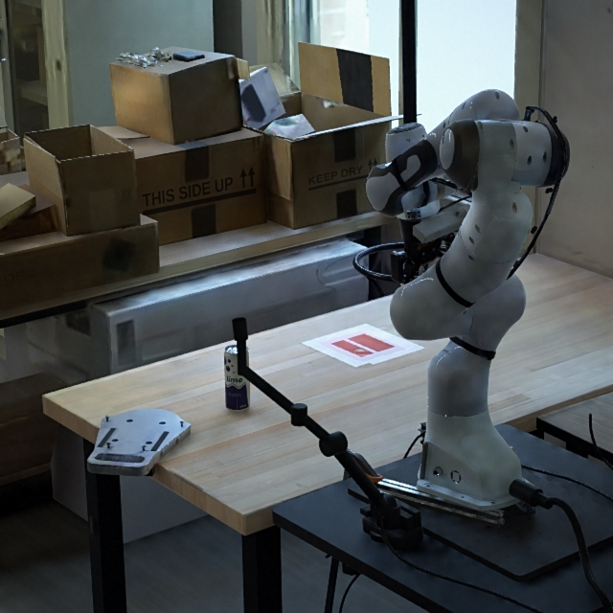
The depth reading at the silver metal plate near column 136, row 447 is three hundred fifty-five centimetres.
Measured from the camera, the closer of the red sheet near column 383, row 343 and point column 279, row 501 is point column 279, row 501.
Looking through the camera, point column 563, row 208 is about four hundred sixty-four centimetres away.
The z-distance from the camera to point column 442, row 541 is three hundred fifteen centimetres.
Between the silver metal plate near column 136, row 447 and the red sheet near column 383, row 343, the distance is eighty centimetres.
